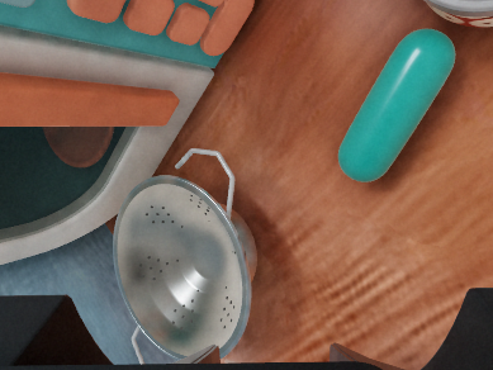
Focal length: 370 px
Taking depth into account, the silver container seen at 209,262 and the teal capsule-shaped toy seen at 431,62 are 0.169 m apart.
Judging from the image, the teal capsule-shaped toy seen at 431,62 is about 0.069 m long.
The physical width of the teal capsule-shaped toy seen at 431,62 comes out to 0.024 m.
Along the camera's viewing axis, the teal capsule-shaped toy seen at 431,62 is 0.146 m out.
